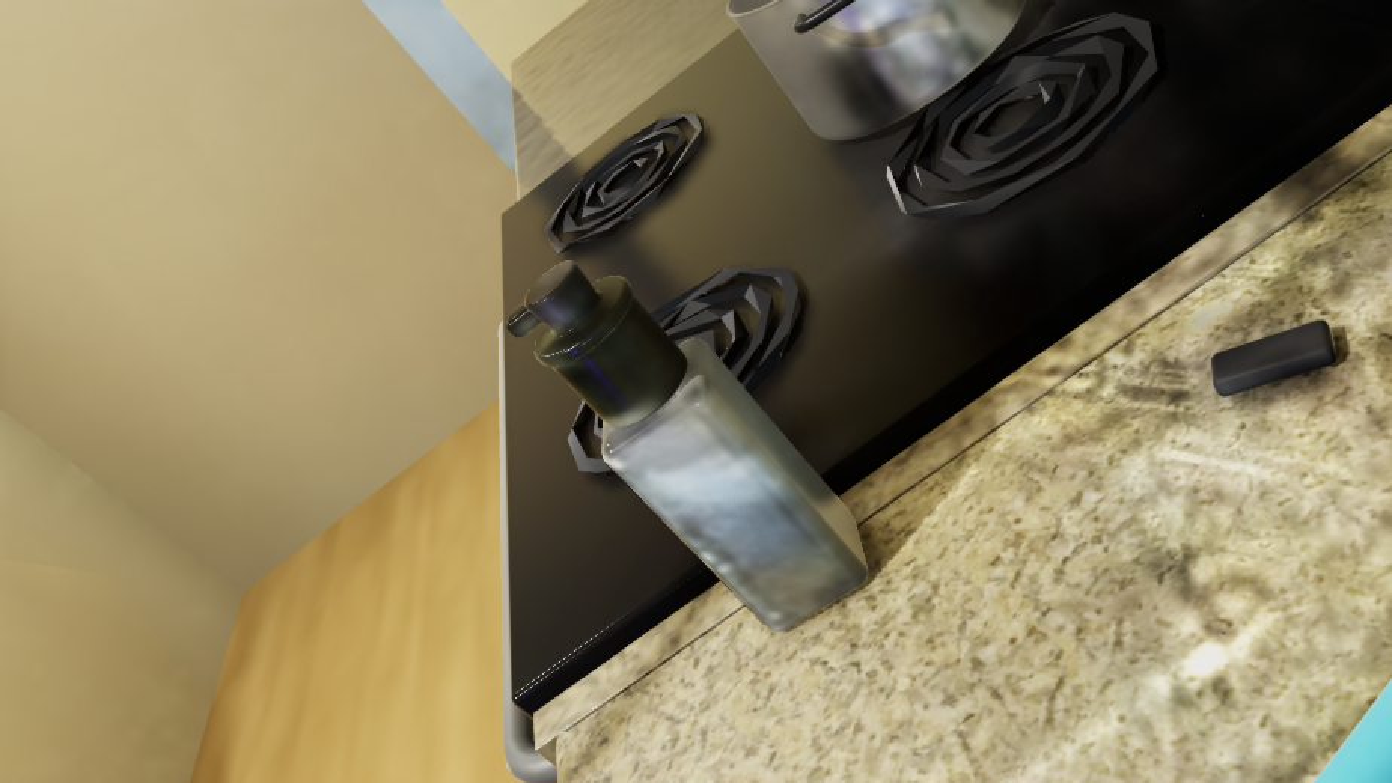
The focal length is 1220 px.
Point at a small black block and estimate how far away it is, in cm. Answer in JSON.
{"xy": [1278, 360], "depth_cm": 46.3}
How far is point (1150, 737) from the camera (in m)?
0.395
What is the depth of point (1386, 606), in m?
0.378
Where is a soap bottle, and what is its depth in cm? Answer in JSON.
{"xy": [699, 453], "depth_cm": 48.2}
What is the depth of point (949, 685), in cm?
46.2
